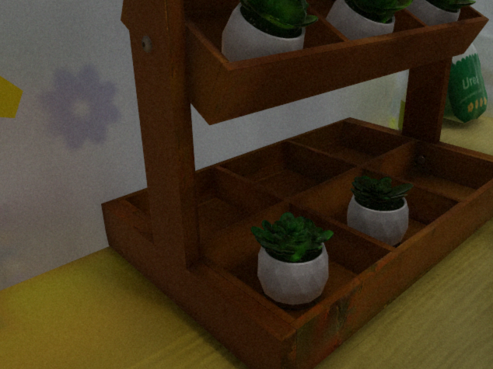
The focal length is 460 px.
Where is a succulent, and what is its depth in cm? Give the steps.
Location: (267, 27)
Endpoints: (228, 20), (317, 16)
Apparent size = √((317 − 228)² + (20 − 16)²) = 89 px
Real size ≈ 6.4 cm
Depth = focal length × real size ÷ apparent size = 460 × 6.4 ÷ 89 = 33.1 cm
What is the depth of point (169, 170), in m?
0.342
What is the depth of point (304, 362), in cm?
32.4
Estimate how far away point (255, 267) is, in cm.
43.5
